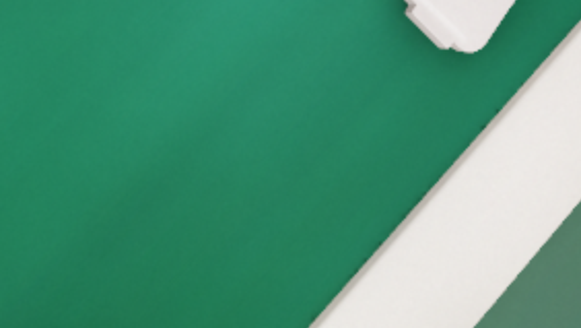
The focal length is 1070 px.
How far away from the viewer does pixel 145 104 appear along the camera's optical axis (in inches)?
11.49

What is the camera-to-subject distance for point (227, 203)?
308mm

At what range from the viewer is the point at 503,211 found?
350mm

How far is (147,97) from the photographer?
292 mm

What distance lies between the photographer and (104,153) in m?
0.29

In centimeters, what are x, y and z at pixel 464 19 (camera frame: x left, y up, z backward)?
(-5.3, 4.4, -32.8)

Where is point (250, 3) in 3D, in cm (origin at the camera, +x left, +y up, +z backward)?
(1.1, 4.5, -30.3)

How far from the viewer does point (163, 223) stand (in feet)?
0.98

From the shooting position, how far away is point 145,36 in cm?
28.9

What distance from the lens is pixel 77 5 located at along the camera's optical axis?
279 millimetres

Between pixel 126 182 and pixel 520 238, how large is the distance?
5.39 inches

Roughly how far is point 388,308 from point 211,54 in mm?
98

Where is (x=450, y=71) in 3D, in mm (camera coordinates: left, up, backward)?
(-50, 29, -339)

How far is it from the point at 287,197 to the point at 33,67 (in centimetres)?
8.5

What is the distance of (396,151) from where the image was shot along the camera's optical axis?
33.3 centimetres

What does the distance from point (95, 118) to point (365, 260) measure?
9.9 cm
